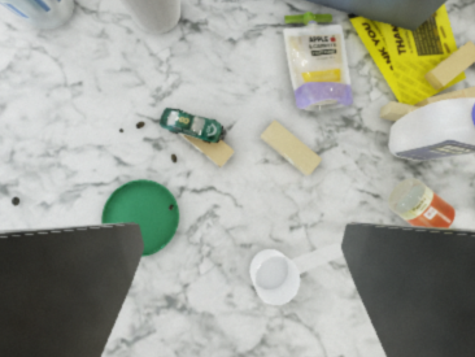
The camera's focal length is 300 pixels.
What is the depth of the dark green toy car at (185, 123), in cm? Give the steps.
Real size: about 7.3 cm
Edges: (161, 117), (223, 134)
Apparent size = sqrt((223 - 161)^2 + (134 - 117)^2) = 64 px
Distance = focal length * real size / apparent size = 300 * 7.3 / 64 = 34.2 cm
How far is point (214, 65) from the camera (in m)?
0.381
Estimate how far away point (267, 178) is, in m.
0.360
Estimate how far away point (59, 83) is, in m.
0.366
